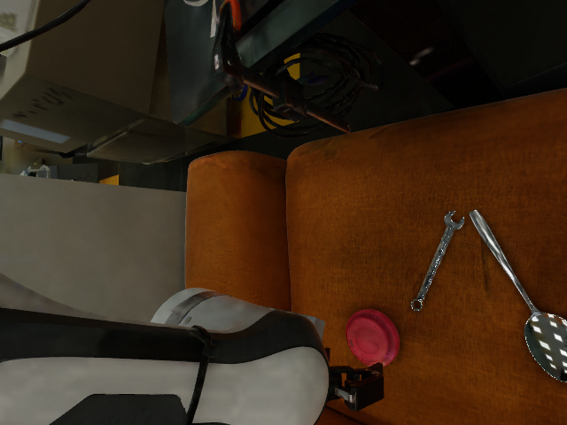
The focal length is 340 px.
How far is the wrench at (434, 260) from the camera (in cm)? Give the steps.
Physical size: about 15.4 cm
Endpoints: (412, 307), (454, 221)
Apparent size = sqrt((454 - 412)^2 + (307 - 221)^2) = 96 px
Depth = focal length * physical size / apparent size = 340 * 15.4 / 96 = 54.5 cm
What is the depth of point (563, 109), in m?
0.447
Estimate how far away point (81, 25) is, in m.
1.003
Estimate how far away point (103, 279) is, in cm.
70.9
